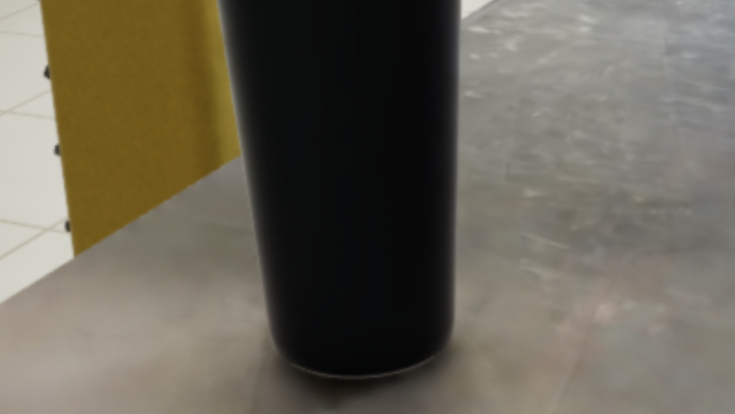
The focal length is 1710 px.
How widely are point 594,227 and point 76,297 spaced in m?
0.218

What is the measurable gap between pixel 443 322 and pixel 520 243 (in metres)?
0.105

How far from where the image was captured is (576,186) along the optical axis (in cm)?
76.9

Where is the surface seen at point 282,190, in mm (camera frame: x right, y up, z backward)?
(-29, 6, -585)

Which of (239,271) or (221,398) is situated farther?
(239,271)

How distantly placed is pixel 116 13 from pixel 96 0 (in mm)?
20

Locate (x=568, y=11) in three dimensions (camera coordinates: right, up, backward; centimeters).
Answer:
(12.1, 11.7, -102.9)

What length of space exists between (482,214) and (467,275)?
63 mm

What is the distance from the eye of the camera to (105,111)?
1.343 meters

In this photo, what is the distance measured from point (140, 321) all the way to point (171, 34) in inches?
25.32

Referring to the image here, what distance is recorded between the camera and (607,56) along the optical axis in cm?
94.4

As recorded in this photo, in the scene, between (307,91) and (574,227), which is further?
(574,227)

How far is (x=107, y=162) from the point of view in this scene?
1362 millimetres

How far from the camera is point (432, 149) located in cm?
58.5

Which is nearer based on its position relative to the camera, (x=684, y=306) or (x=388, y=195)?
(x=388, y=195)

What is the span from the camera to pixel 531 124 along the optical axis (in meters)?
0.849

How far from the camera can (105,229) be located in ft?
4.557

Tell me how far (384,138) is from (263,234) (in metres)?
0.062

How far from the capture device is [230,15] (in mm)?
571

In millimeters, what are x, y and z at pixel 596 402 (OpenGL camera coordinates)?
(78, -66, -587)

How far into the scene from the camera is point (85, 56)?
4.372ft

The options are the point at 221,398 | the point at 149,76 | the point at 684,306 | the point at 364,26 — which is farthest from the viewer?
the point at 149,76

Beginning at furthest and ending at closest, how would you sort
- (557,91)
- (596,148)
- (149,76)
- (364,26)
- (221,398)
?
(149,76)
(557,91)
(596,148)
(221,398)
(364,26)
